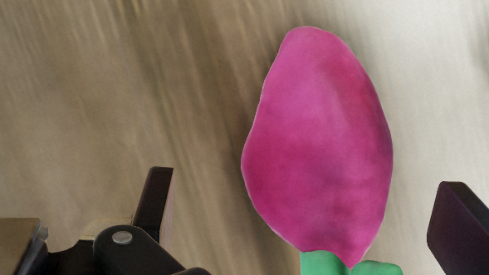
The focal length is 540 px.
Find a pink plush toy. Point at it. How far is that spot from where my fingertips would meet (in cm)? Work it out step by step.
Where the fingertips would meet: at (297, 186), depth ≈ 17.1 cm
Pink plush toy: at (312, 83), depth ≈ 15.6 cm
Forward = object depth - fingertip depth = 15.6 - 17.1 = -1.5 cm
Right of the fingertips ≈ 0.2 cm
Down from the fingertips ≈ -3.0 cm
Total distance = sqrt(forward^2 + right^2 + down^2) = sqrt((-1.5)^2 + 0.2^2 + (-3.0)^2) = 3.4 cm
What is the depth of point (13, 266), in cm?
9.7
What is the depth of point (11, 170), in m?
0.209
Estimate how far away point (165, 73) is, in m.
0.197
